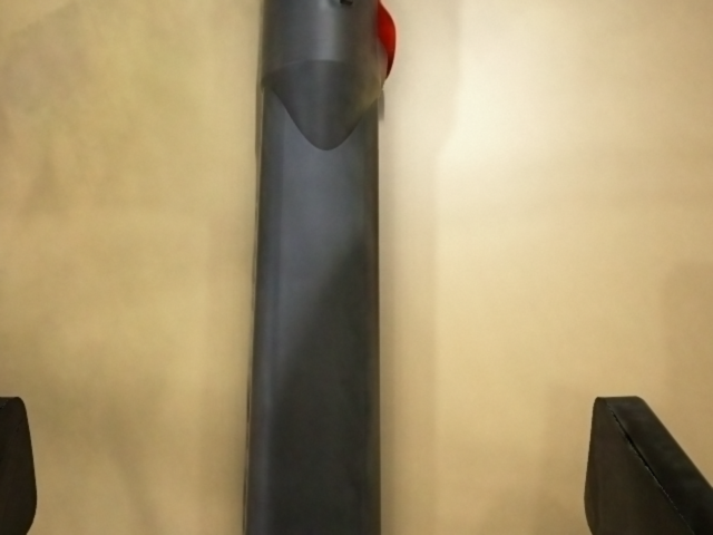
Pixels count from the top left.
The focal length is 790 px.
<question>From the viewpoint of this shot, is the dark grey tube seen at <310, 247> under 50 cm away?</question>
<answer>yep</answer>
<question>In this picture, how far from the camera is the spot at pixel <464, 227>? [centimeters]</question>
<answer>23.0 cm</answer>
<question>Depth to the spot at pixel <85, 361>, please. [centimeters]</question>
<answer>21.8 cm</answer>
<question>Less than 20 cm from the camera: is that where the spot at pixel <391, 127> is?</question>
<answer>nope</answer>
